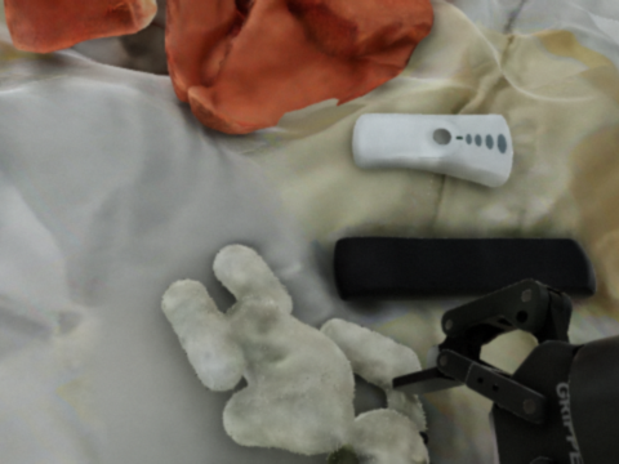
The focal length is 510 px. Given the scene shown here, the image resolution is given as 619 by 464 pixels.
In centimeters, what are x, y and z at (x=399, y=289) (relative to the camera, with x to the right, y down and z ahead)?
(6.6, 4.2, 37.9)

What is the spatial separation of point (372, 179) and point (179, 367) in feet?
0.698

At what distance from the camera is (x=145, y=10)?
464mm

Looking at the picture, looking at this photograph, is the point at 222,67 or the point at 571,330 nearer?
the point at 571,330

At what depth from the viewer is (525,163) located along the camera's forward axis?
1.504 ft

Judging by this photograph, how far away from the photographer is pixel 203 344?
0.286 metres

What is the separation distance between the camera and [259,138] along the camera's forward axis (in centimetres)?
44.1

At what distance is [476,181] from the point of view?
0.438 metres

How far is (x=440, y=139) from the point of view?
1.373 ft

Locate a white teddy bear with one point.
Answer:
[246,337]

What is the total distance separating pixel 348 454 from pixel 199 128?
0.289 m

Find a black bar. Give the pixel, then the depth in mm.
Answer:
(516, 259), 406 mm

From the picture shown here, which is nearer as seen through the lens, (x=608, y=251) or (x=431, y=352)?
(x=431, y=352)

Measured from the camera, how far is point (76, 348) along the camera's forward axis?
31.1 cm

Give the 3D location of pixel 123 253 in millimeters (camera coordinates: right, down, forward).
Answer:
(-134, 15, 362)

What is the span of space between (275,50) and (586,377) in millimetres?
375

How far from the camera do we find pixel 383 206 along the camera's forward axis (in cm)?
42.1

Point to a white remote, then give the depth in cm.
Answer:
[375,139], 42.2 cm

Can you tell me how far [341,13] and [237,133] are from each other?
142 millimetres

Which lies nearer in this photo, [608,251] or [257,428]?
[257,428]
